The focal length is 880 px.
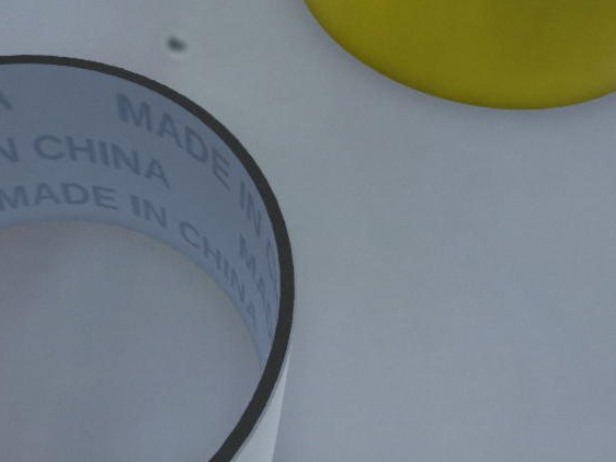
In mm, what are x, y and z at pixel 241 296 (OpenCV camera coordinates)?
(-12, 12, 158)

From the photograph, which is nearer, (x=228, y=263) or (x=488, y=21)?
(x=228, y=263)

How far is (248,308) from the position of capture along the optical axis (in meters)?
0.156

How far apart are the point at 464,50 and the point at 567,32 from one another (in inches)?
0.79

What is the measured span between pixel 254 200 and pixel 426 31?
74 millimetres

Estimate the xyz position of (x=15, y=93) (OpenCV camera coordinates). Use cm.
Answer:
(-4.8, -2.2, 14.0)

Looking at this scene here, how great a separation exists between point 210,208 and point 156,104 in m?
0.021

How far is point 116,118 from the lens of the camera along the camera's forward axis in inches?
5.64

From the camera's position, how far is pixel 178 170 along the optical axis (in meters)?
0.147

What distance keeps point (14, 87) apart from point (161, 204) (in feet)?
0.114

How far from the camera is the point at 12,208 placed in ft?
0.542

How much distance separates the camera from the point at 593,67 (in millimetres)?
190

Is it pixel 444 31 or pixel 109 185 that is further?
pixel 444 31

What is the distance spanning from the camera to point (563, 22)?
0.578 ft

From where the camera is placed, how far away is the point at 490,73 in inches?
7.43

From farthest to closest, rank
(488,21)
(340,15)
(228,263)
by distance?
(340,15) → (488,21) → (228,263)

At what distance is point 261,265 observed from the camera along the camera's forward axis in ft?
0.447
